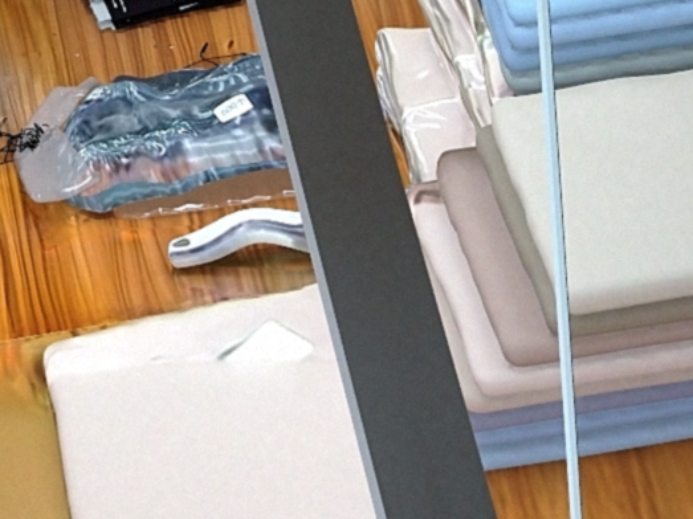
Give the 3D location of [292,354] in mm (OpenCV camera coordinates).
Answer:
(-43, 75, 3978)

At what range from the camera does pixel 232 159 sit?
4201 mm

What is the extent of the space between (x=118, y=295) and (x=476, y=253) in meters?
0.358

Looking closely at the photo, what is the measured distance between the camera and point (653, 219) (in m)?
3.848

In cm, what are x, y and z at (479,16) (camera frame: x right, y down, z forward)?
(10.9, -19.9, 415.1)

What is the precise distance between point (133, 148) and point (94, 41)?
0.235 metres

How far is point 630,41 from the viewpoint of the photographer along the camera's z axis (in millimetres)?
4012

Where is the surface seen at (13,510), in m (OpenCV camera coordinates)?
(-0.256, 0.193, 3.887)

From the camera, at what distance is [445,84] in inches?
166.28

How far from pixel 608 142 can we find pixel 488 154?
103 millimetres

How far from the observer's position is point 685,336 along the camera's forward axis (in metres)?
3.833

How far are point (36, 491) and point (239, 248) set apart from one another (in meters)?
0.333

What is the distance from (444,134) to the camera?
4161 mm

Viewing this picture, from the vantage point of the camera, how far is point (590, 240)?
3833 millimetres

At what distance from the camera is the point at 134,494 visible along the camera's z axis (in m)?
3.857

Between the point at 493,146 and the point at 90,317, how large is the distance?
37.2cm

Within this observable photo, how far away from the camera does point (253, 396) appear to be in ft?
12.920

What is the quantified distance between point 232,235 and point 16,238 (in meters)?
0.198
